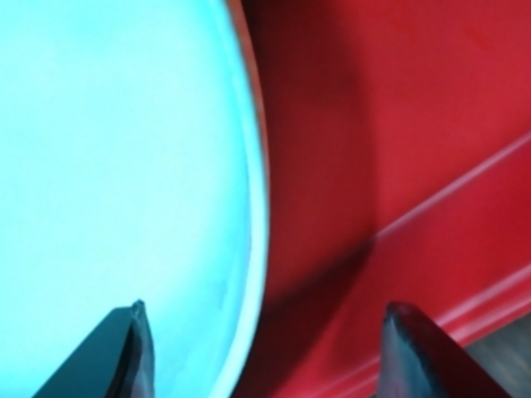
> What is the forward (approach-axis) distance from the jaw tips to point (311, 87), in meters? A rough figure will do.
0.04 meters
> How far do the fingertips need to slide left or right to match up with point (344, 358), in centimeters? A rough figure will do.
1 centimeter to the right
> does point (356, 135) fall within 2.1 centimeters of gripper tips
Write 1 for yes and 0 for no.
0
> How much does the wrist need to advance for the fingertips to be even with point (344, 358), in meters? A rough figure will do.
0.02 meters
